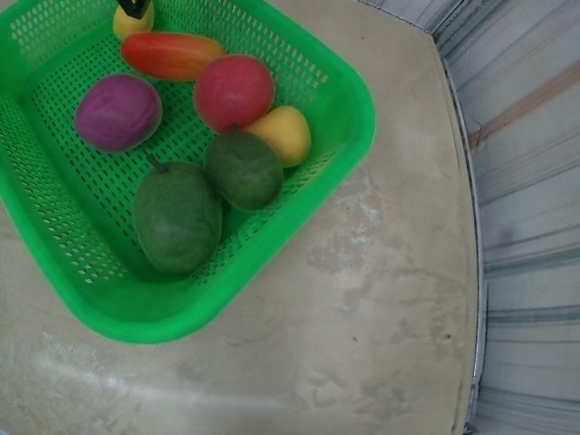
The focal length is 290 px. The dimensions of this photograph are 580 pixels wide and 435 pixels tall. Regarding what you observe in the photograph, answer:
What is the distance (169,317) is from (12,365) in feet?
0.737

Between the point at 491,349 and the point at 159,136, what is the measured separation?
0.501 metres

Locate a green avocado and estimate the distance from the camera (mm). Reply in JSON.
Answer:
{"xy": [243, 171], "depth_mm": 198}

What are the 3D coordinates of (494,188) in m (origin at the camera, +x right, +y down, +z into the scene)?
(0.319, -0.046, 0.373)

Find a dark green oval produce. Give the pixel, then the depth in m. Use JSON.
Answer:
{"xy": [175, 207], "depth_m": 0.180}

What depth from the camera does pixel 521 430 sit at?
8.57 inches

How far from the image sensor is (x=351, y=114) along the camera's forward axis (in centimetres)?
21.6

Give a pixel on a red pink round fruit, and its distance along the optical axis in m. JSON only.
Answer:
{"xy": [232, 81], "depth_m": 0.213}

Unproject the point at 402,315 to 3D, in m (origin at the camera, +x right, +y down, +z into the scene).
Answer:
(0.120, 0.105, 0.282)

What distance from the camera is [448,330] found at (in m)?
0.294

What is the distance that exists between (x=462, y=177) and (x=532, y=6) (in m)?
0.339

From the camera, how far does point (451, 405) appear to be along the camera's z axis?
0.271 meters

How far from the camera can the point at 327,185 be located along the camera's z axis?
0.176 metres

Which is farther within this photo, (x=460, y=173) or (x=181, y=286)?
(x=460, y=173)

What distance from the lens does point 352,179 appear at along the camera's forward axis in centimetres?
30.5

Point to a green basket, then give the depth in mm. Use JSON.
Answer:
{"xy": [351, 128], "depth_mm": 211}

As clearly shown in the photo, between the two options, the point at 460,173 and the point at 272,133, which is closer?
the point at 272,133

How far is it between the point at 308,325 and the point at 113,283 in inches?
6.68

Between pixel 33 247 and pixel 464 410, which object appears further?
pixel 464 410

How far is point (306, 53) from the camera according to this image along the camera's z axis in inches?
8.58

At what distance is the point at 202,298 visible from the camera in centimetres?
14.1
